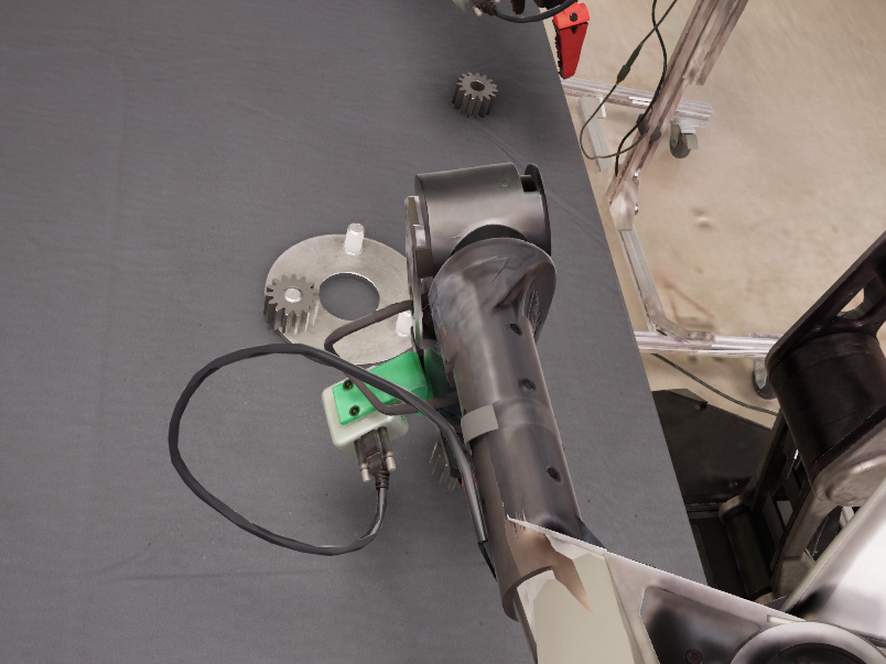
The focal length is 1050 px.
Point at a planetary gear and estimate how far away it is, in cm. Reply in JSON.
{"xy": [476, 104], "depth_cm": 104.7}
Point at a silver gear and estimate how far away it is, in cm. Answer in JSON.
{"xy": [281, 307], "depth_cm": 81.3}
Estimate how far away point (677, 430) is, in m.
1.61
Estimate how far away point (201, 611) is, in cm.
68.7
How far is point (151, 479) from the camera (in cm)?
73.6
